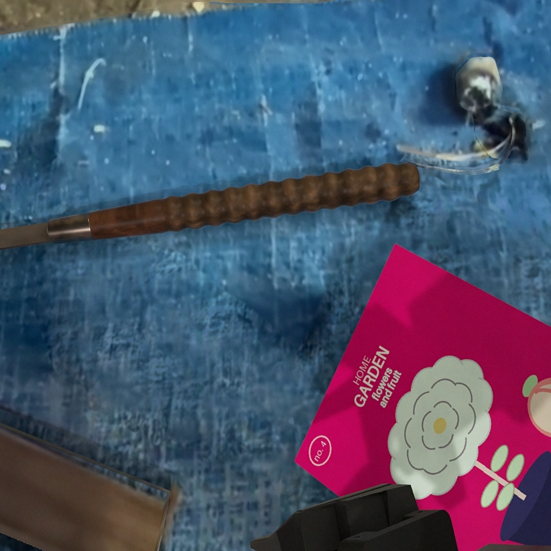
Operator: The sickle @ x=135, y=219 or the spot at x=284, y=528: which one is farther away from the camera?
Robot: the sickle @ x=135, y=219
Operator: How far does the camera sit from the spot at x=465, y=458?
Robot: 0.36 m
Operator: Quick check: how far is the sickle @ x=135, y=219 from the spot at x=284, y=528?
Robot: 0.32 m
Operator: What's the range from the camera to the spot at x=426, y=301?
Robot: 0.39 m
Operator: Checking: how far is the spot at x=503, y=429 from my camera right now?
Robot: 0.36 m
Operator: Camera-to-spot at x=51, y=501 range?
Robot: 0.43 m
